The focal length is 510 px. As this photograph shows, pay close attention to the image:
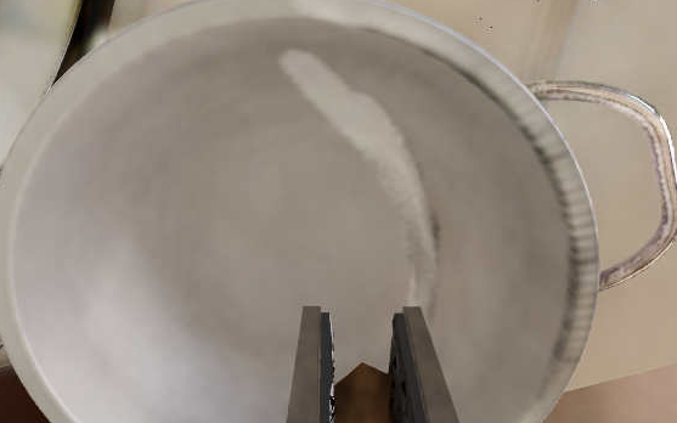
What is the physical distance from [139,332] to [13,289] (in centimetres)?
7.0

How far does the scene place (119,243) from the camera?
0.766 feet

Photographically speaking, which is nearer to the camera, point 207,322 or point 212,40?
point 212,40

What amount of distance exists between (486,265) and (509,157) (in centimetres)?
6.2

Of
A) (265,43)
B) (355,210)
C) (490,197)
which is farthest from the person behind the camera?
(355,210)

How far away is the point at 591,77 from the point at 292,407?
0.206 m

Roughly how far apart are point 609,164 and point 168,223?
0.211 metres

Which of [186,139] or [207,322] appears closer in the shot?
[186,139]

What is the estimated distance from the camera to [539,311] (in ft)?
0.700

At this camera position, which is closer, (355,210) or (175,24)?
(175,24)

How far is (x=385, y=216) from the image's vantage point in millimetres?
249

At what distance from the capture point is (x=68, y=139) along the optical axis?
17.6cm

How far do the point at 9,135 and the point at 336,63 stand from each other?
0.152 meters

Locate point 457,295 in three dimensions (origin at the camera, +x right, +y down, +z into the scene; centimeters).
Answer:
(5.8, 4.1, 25.2)

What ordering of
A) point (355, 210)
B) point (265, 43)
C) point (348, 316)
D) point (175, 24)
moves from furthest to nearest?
point (348, 316), point (355, 210), point (265, 43), point (175, 24)

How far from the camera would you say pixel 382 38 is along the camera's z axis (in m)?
0.162

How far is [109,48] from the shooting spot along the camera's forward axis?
155mm

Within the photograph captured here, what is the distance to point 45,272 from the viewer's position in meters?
0.201

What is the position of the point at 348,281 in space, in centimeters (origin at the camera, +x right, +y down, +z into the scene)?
(0.5, 3.5, 26.1)

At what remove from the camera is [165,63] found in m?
0.175

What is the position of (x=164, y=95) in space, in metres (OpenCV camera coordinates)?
(-0.069, -0.046, 0.200)

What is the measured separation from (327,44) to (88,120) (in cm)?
8.9

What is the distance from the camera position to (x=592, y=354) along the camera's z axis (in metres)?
0.284
